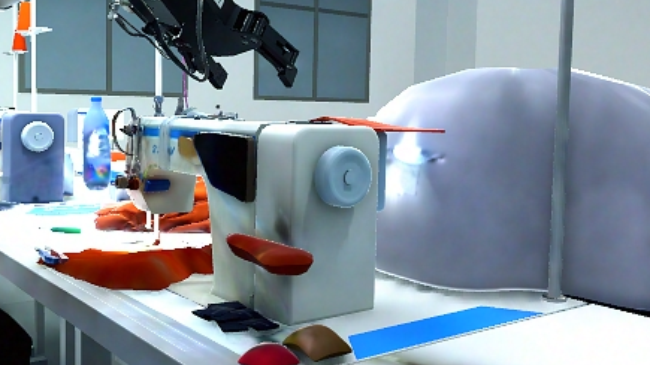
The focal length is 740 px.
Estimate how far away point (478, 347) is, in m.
0.75
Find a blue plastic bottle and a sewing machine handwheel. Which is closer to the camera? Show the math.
Blue plastic bottle: at (96, 142), depth ≈ 203.5 cm
Sewing machine handwheel: at (347, 187), depth ≈ 81.5 cm
Comparison: 81.5 < 203.5
Closer to the camera: sewing machine handwheel
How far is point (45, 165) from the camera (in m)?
1.76
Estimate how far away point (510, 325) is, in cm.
83.4
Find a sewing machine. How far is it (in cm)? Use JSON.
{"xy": [2, 129], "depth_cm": 176.6}
